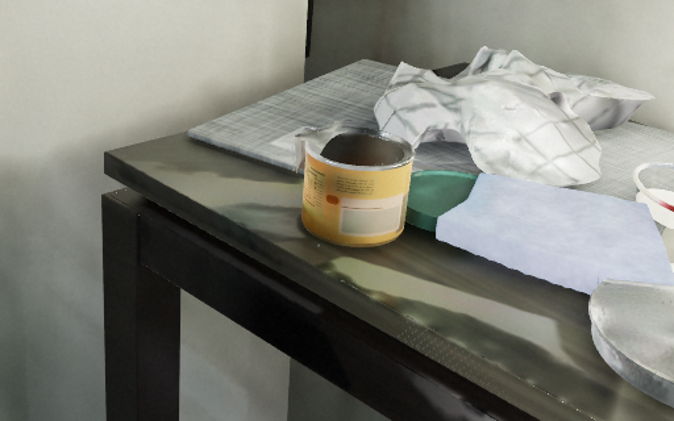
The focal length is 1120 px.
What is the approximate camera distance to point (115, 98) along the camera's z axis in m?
1.13

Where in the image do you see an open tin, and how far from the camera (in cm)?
[340, 203], 84.0 cm

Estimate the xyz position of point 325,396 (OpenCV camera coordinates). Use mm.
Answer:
(-17, 278, 1680)

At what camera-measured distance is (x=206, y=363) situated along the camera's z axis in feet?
4.49

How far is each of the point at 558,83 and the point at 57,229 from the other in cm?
52.1

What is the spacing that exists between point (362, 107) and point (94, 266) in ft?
1.09

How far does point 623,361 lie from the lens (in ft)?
2.34

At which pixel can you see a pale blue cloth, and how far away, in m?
(577, 225), 0.864 m

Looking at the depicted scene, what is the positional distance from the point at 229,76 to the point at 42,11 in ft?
0.81

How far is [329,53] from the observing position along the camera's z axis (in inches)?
58.83

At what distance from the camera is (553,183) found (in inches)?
37.62

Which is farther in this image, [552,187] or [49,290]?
[49,290]

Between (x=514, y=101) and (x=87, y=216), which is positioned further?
(x=87, y=216)

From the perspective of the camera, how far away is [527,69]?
3.518 ft

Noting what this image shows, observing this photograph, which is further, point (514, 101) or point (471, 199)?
point (514, 101)

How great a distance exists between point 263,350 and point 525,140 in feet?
1.89

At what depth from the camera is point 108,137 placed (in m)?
1.14

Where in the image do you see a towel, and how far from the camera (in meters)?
[492,100], 1.018 meters

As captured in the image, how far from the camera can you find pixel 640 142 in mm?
1099

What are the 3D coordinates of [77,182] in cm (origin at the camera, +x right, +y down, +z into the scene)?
(-26.3, -2.9, 113.6)
